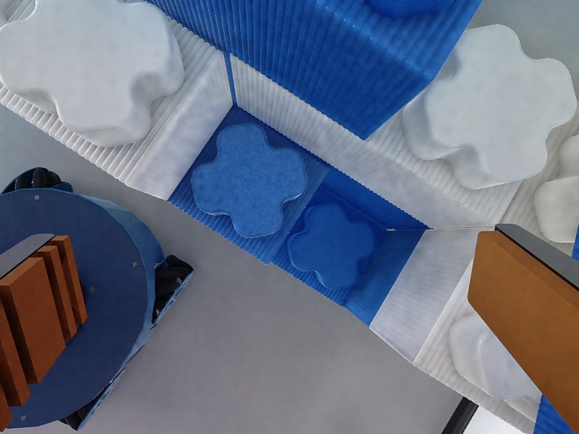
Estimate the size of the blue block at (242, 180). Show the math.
Real span ≈ 15.1 cm
Opposite edges: (199, 152), (298, 217)
Span in pixels = √((298 - 199)² + (217 - 152)²) = 118 px
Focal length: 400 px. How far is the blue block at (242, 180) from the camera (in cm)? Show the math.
Distance = focal length · real span / span in pixels = 400 · 15.1 / 118 = 51.2 cm
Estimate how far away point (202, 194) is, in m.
0.464
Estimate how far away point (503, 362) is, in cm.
33.0
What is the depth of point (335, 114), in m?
0.359
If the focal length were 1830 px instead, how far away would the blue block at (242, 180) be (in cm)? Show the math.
Distance = focal length · real span / span in pixels = 1830 · 15.1 / 118 = 234.2 cm
